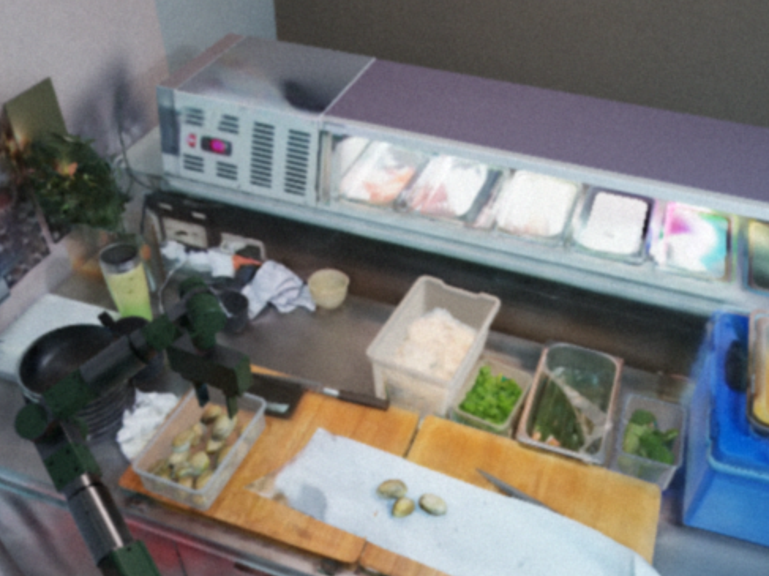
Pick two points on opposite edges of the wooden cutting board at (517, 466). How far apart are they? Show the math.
Physical size ≈ 49.3 cm
Endpoints: (421, 425), (656, 526)
Apparent size = sqrt((656 - 421)^2 + (526 - 425)^2) = 256 px
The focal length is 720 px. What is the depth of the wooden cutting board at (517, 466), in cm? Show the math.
Depth = focal length * physical size / apparent size = 720 * 49.3 / 256 = 138.7 cm
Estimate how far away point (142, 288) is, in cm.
167.6
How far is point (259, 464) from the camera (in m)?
1.43
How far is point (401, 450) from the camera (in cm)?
145.6
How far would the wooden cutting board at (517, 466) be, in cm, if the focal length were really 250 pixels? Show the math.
Depth = focal length * physical size / apparent size = 250 * 49.3 / 256 = 48.1 cm
